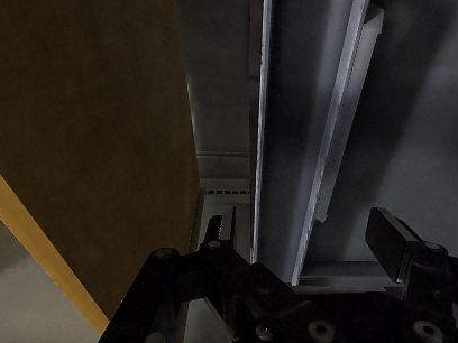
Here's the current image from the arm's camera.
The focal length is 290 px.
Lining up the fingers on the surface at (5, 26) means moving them 17 cm left and 10 cm up.
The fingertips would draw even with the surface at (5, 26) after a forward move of 5 cm.
